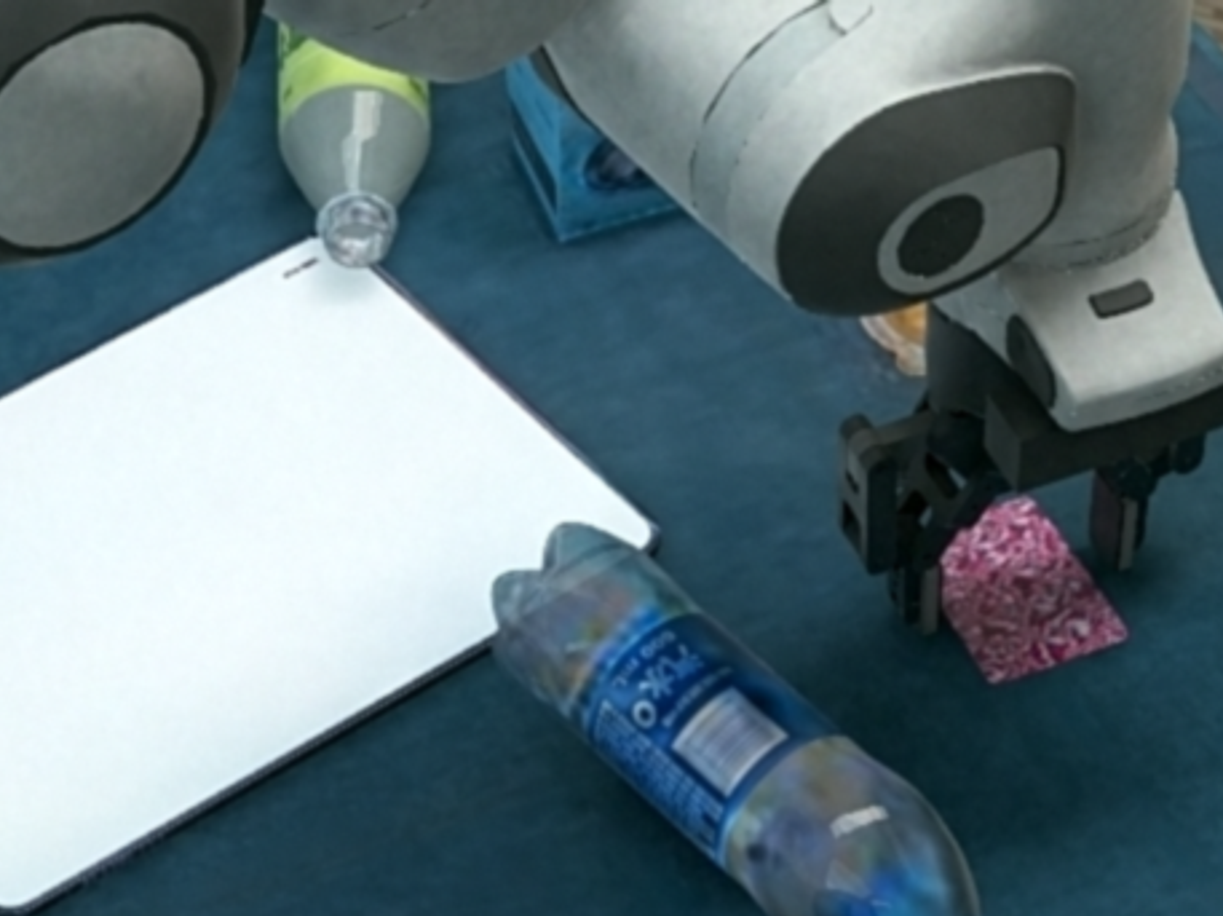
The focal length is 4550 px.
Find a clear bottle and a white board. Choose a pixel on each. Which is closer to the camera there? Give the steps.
Clear bottle: pixel (820, 839), depth ≈ 153.8 cm
White board: pixel (89, 528), depth ≈ 172.9 cm
Compare the depths: 153.8 < 172.9
Closer to the camera: clear bottle
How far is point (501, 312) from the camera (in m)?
1.80
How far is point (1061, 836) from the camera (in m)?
1.61
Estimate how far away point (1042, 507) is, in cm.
171.8
